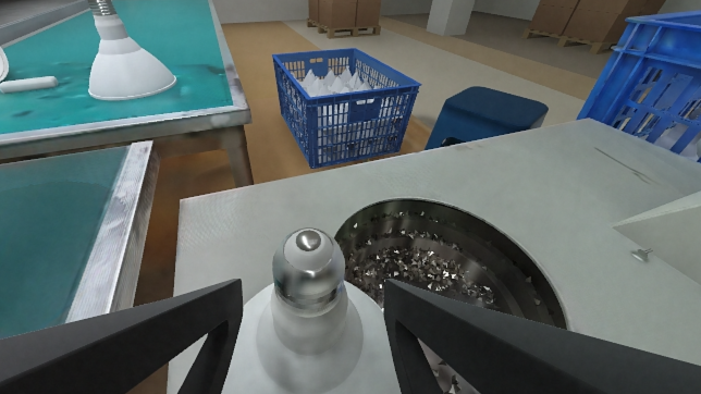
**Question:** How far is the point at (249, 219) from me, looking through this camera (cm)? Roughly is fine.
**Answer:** 26 centimetres

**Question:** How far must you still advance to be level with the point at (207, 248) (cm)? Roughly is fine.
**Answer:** 13 centimetres

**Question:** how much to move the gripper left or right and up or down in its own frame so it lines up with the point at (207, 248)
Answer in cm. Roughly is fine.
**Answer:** left 10 centimetres; down 4 centimetres

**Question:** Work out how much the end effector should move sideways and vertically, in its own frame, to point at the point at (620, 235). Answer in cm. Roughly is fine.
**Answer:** right 29 centimetres; down 4 centimetres

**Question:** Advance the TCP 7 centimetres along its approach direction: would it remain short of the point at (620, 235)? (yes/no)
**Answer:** yes

